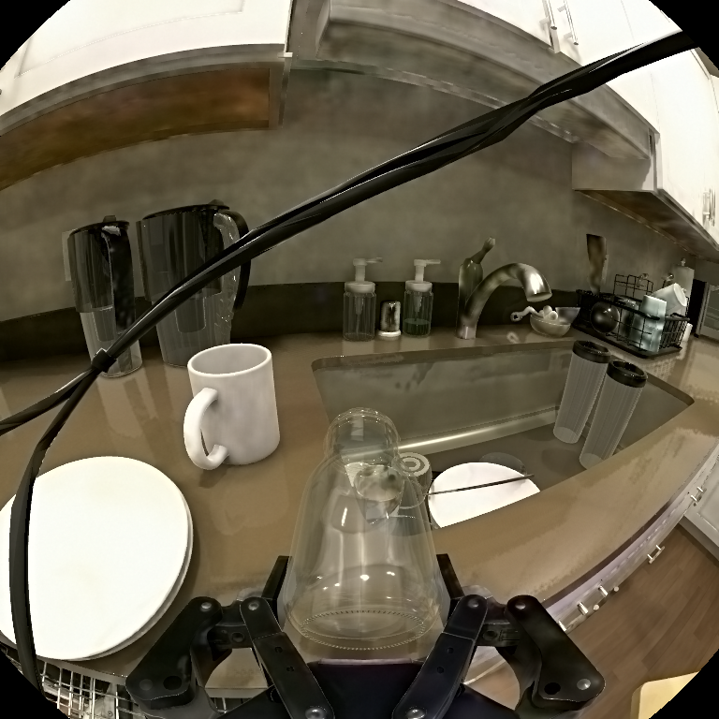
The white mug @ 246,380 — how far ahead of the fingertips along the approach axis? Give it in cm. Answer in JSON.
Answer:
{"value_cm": 11.2}
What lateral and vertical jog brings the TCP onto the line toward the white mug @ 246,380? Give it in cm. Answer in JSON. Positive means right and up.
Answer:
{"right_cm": -9.7, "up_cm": 9.2}
